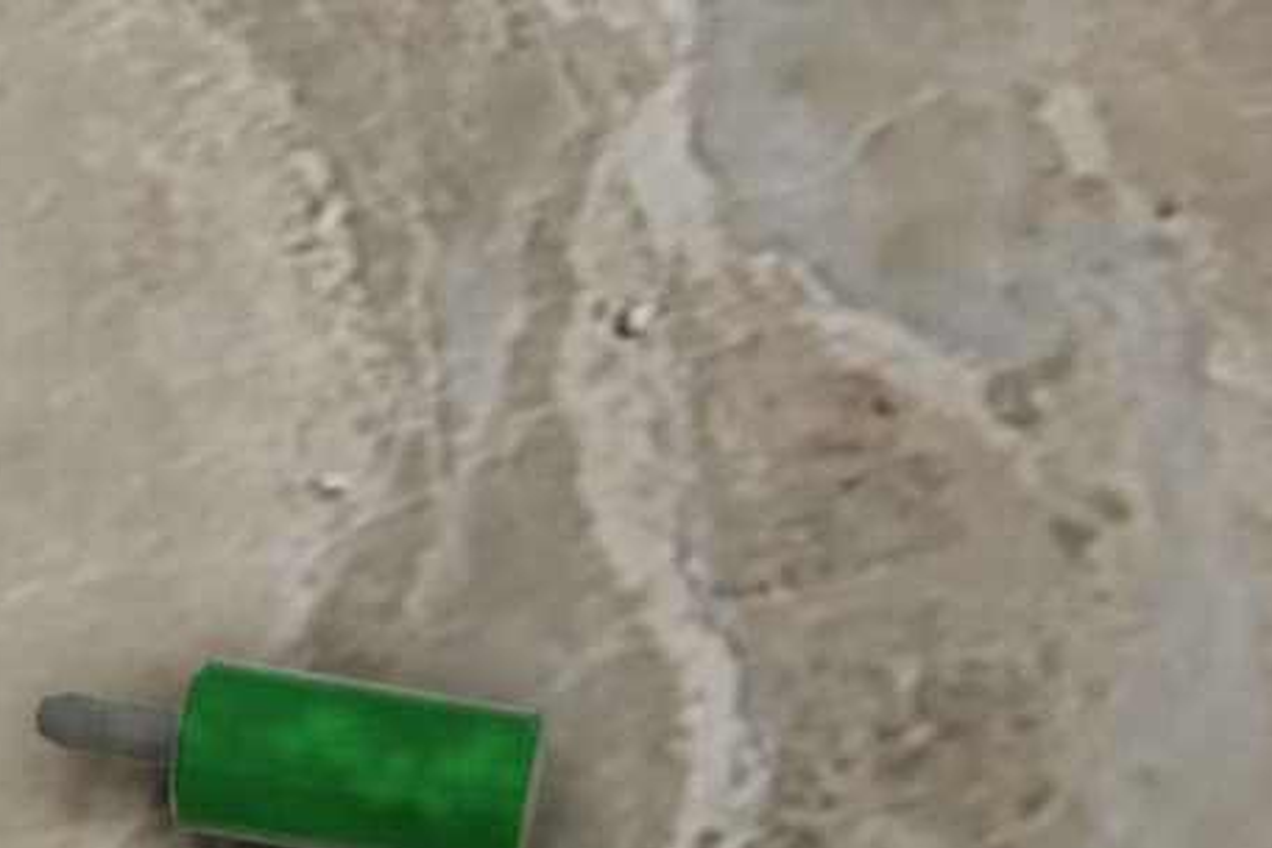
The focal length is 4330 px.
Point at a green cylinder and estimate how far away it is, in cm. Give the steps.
Location: (400, 796)
Endpoints: (36, 715), (537, 800)
Apparent size = sqrt((537 - 36)^2 + (800 - 715)^2) = 508 px
Actual size ≈ 4.4 cm
Depth = focal length * actual size / apparent size = 4330 * 4.4 / 508 = 37.5 cm
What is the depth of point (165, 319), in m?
0.40
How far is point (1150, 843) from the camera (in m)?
0.37
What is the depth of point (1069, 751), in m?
0.38
